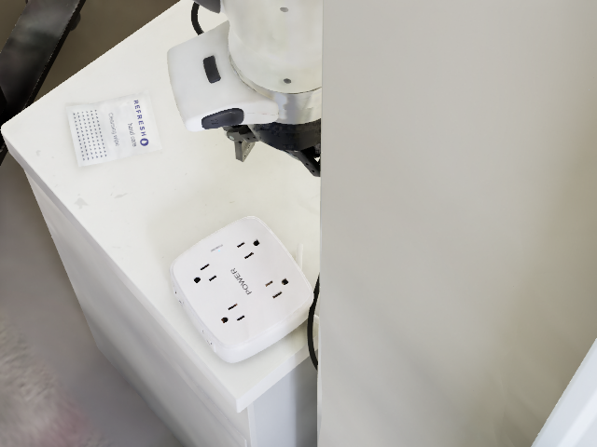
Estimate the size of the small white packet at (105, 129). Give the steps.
Actual span ≈ 8.0 cm
Edge pixels: (71, 137), (154, 120)
Apparent span = sqrt((154 - 71)^2 + (137 - 120)^2) = 85 px
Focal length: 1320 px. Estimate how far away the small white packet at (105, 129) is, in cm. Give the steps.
Depth = focal length * actual span / apparent span = 1320 * 8.0 / 85 = 124.2 cm
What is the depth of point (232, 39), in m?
0.904
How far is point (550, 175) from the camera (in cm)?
50.0
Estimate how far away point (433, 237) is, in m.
0.646
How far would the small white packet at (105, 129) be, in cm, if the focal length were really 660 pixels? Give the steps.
Depth = focal length * actual span / apparent span = 660 * 8.0 / 85 = 62.1 cm
